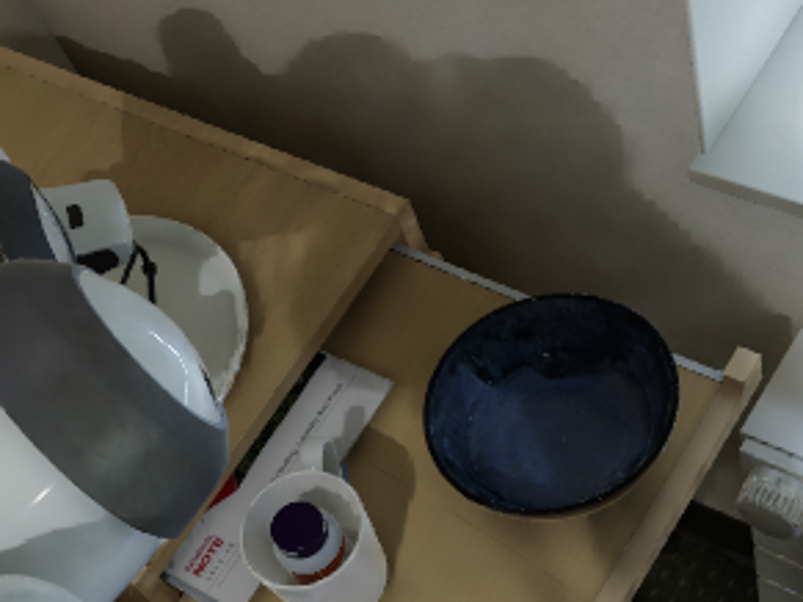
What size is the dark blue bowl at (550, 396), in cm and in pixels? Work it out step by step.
Actual span ≈ 18.6 cm
Opposite edges: (422, 407), (678, 407)
Span in pixels = 678 − 422 = 256 px
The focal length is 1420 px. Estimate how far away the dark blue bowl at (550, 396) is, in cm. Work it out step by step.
Depth = focal length × actual span ÷ span in pixels = 1420 × 18.6 ÷ 256 = 103.2 cm
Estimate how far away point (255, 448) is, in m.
1.15
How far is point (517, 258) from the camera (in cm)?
139.0
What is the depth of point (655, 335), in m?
1.02
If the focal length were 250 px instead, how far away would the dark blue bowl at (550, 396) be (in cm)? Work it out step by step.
Depth = focal length × actual span ÷ span in pixels = 250 × 18.6 ÷ 256 = 18.2 cm
